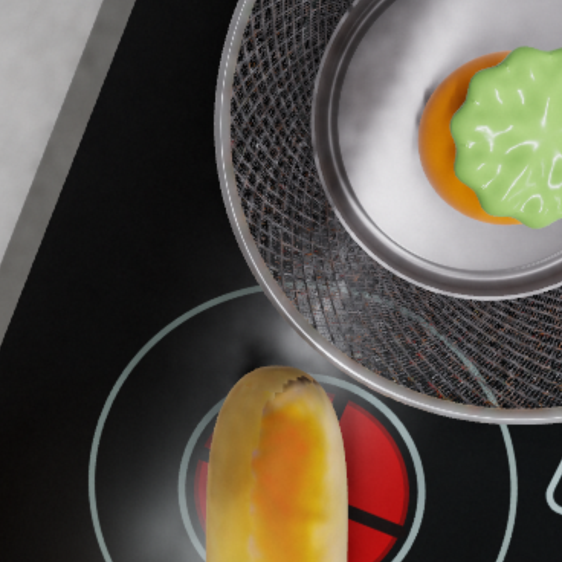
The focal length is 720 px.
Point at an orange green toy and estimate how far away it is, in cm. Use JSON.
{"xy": [510, 132], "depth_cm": 13.5}
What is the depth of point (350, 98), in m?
0.18
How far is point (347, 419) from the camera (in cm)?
19.9
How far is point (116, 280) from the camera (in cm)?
19.6
